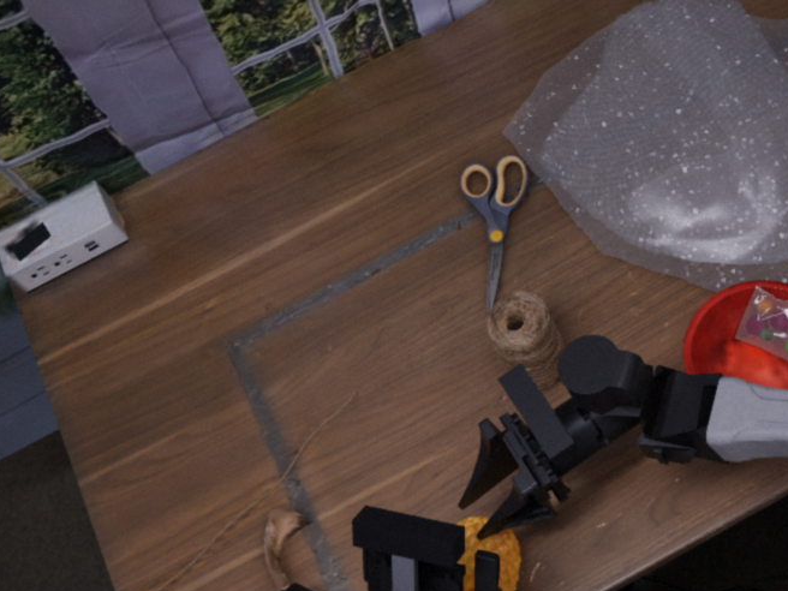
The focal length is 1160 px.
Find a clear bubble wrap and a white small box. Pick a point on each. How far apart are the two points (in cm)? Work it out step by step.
Clear bubble wrap: pixel (669, 106), depth: about 132.0 cm
White small box: pixel (45, 232), depth: about 138.8 cm
Difference in the image plane: about 75.1 cm
Depth difference = 138.8 - 132.0 = 6.8 cm
Straight-line distance = sqrt(difference in the image plane^2 + depth difference^2) = sqrt(75.1^2 + 6.8^2) = 75.4 cm
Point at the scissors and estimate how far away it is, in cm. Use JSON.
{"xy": [496, 208], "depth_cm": 135.8}
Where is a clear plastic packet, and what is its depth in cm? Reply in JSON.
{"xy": [771, 318], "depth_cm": 122.2}
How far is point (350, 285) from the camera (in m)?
1.358
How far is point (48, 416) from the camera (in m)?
1.822
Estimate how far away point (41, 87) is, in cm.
124.5
